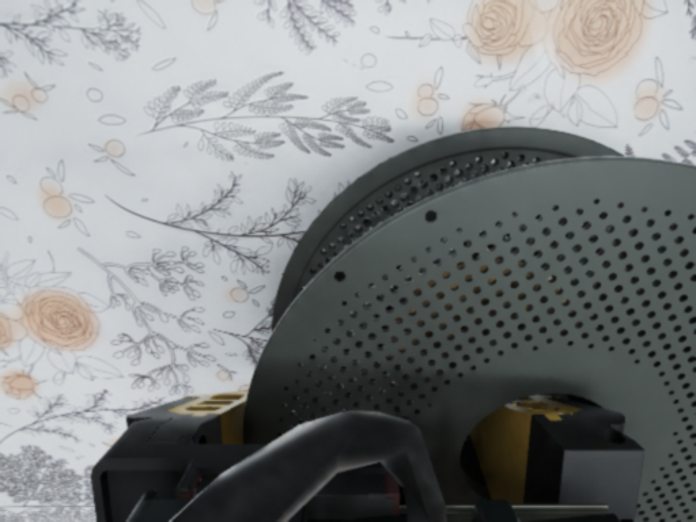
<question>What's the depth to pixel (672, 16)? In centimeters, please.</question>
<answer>17.2 centimeters</answer>
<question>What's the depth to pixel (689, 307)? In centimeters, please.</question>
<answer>12.0 centimeters</answer>
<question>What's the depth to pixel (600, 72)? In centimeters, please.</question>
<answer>18.0 centimeters</answer>
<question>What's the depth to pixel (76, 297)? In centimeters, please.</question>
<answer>21.8 centimeters</answer>
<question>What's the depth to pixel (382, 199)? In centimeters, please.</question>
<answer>17.1 centimeters</answer>
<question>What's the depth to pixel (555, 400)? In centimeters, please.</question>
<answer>14.4 centimeters</answer>
